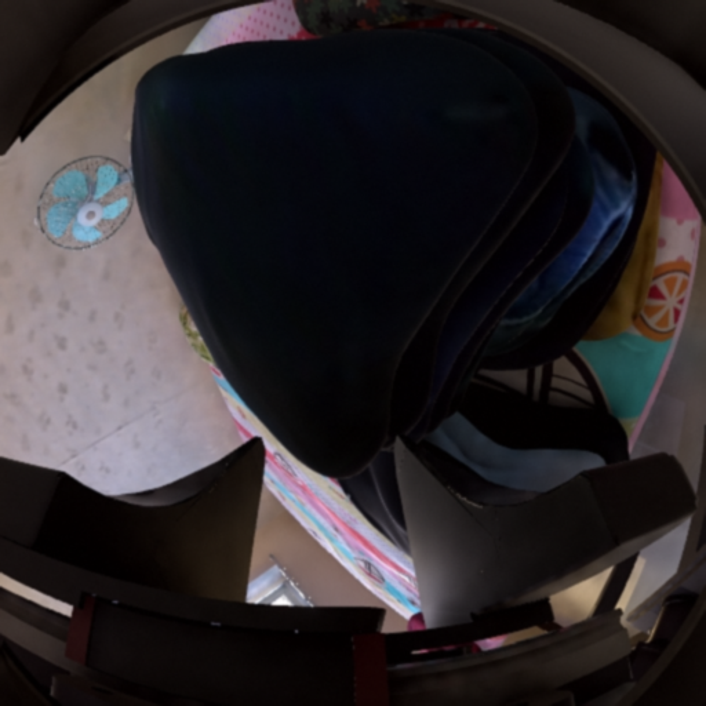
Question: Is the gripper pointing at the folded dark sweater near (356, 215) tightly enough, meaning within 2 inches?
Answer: no

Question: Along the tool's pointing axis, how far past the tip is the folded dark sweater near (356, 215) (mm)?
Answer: About 10 millimetres, forward only.

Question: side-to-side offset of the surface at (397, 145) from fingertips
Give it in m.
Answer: Roughly 0.021 metres to the right.

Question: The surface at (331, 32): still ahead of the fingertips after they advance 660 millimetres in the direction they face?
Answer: no

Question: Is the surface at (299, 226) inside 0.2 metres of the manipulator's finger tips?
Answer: yes

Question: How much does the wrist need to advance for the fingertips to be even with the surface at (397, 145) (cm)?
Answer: Approx. 0.6 centimetres.

